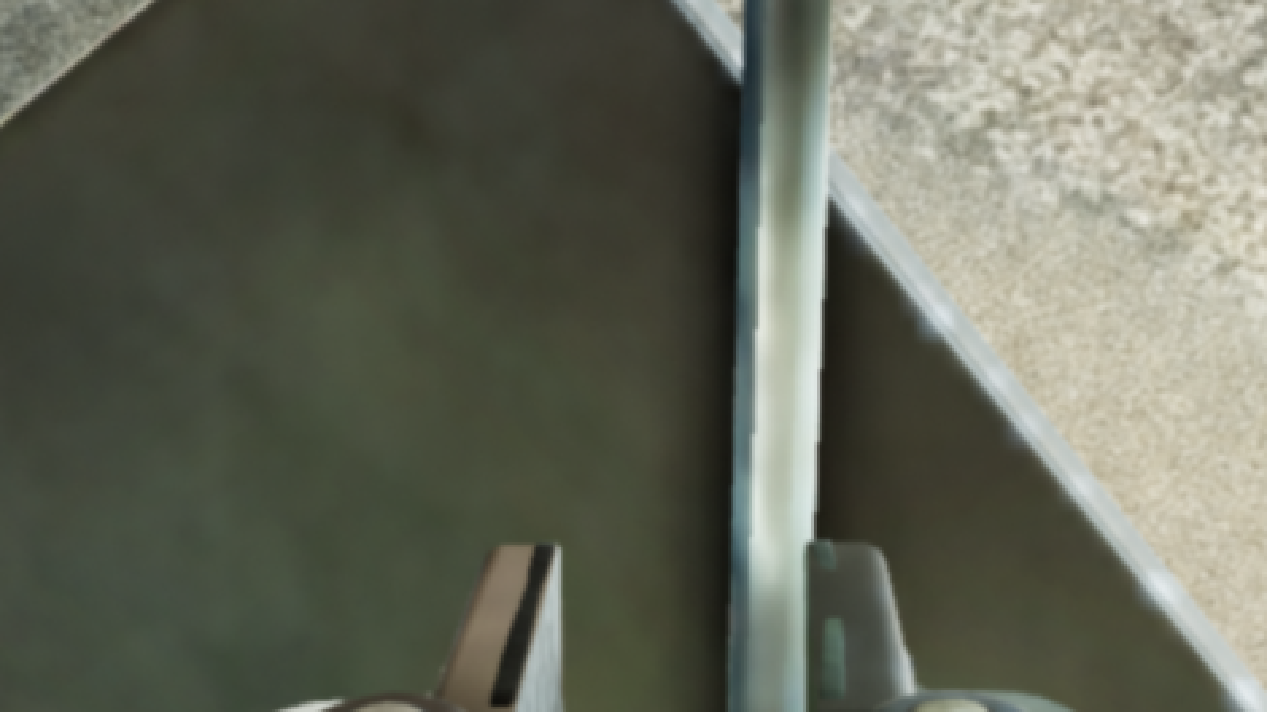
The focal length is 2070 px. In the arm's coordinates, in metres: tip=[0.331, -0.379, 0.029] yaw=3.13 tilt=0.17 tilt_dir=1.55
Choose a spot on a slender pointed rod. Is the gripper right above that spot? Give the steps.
Slender pointed rod: pixel (785, 457)
Spot straight below the gripper: (698, 305)
Error right in the image ~ 0.010 m
Error up in the image ~ -0.015 m
Image right, in the arm's axes = (cos(yaw), sin(yaw)) = (cos(3.13), sin(3.13)) = (-1.000, 0.012)
Image up, in the arm's axes = (-sin(yaw), cos(yaw)) = (-0.012, -1.000)
Move = error right * image right + error up * image up = 0.010 * (-1.000, 0.012) + (-0.015) * (-0.012, -1.000) = (-0.010, 0.015) m
Goal = tip + move = (0.331, -0.379) + (-0.010, 0.015) = (0.321, -0.364) m
Distance to move = sqrt((-0.010)**2 + 0.015**2) = 0.018 m
Lined up (within 0.02 m)? 0.018 < 0.02, so yes
